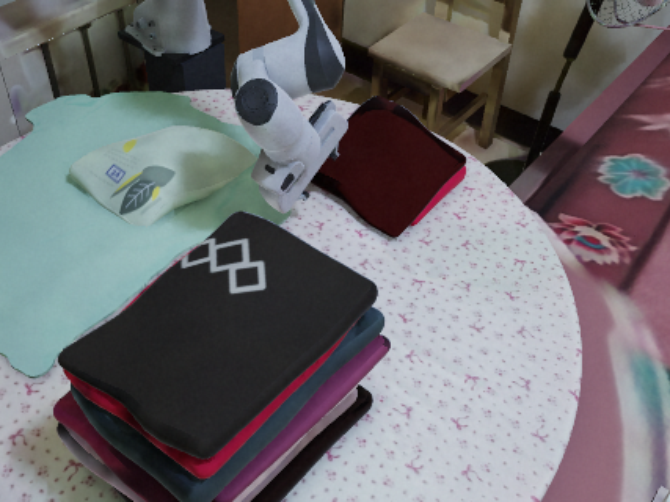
which nearer the folded maroon shirt seen at (382, 182) vs the wooden chair seen at (455, 58) ... The folded maroon shirt
depth of the folded dark teal shirt seen at (350, 345) ... 0.93 m
camera depth of the folded red shirt seen at (190, 466) ... 0.79 m
more remote of pixel (328, 118) and pixel (167, 347) ... Pixel (328, 118)
camera depth of the folded black shirt seen at (204, 314) ... 0.91 m
the folded purple shirt seen at (338, 383) range from camera ... 0.94 m
measured distance the wooden chair seen at (455, 58) to the folded red shirt seen at (190, 466) ... 1.99 m
